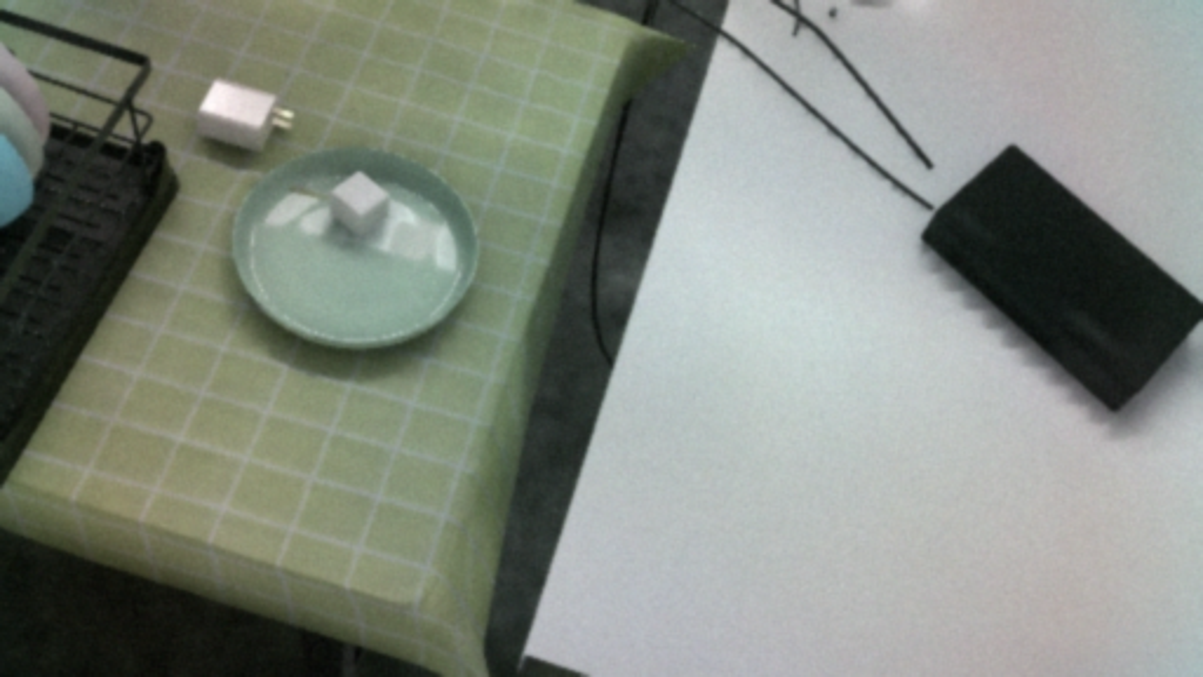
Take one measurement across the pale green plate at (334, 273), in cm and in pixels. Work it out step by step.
True size ≈ 18.5 cm
Edge pixels: (233, 247), (478, 247)
Size in pixels = 478 − 233 = 245 px
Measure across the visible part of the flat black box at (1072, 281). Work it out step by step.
True size ≈ 19.3 cm
Edge pixels: (966, 185), (1164, 364)
Size in pixels = √((1164 − 966)² + (364 − 185)²) = 267 px
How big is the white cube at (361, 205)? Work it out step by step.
True size ≈ 4.1 cm
Edge pixels: (340, 184), (379, 223)
Size in pixels = √((379 − 340)² + (223 − 184)²) = 55 px
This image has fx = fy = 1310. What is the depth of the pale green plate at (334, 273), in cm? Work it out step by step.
Distance from the camera = focal length × true size ÷ size in pixels = 1310 × 18.5 ÷ 245 = 98.9 cm
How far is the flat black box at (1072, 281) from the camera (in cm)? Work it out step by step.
Distance from the camera = focal length × true size ÷ size in pixels = 1310 × 19.3 ÷ 267 = 94.7 cm
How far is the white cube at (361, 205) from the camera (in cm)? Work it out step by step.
Distance from the camera = focal length × true size ÷ size in pixels = 1310 × 4.1 ÷ 55 = 97.7 cm
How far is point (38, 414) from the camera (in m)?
0.89
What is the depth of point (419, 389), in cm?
96.2
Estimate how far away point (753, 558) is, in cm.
83.4
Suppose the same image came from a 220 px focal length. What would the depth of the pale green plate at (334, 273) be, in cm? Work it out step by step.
Distance from the camera = focal length × true size ÷ size in pixels = 220 × 18.5 ÷ 245 = 16.6 cm
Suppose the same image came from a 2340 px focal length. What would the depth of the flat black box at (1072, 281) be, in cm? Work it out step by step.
Distance from the camera = focal length × true size ÷ size in pixels = 2340 × 19.3 ÷ 267 = 169.1 cm
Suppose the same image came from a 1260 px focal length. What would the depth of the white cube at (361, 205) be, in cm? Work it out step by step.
Distance from the camera = focal length × true size ÷ size in pixels = 1260 × 4.1 ÷ 55 = 93.9 cm
